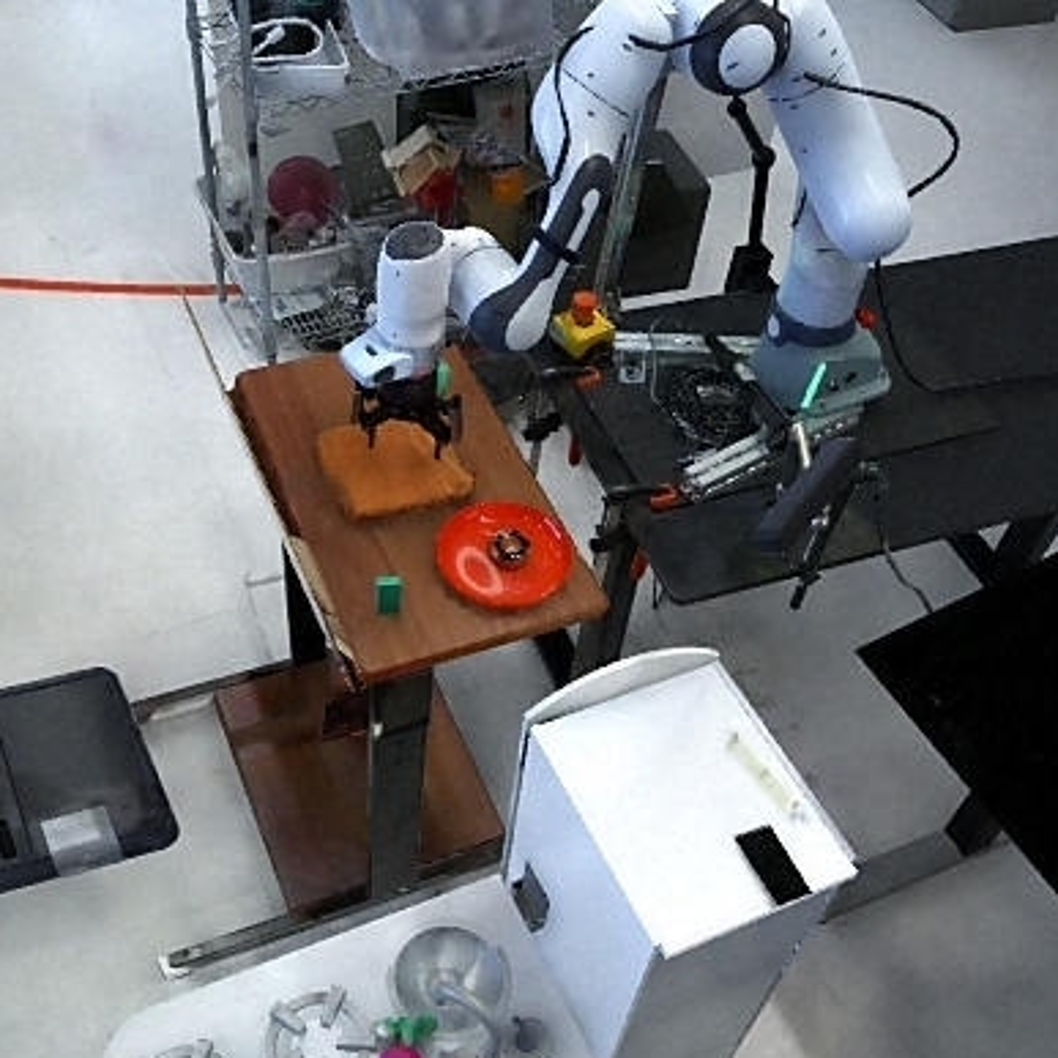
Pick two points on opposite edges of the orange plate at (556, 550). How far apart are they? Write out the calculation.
Real size ≈ 18.7 cm
Opposite edges: (435, 553), (573, 553)
Size in pixels = 573 - 435 = 138 px
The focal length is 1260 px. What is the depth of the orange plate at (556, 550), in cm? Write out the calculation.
Depth = focal length * real size / size in pixels = 1260 * 18.7 / 138 = 170.7 cm
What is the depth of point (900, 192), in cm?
157.8
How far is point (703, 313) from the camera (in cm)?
210.9
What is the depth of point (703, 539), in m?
1.769
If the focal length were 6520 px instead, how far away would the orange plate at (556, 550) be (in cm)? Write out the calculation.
Depth = focal length * real size / size in pixels = 6520 * 18.7 / 138 = 883.5 cm
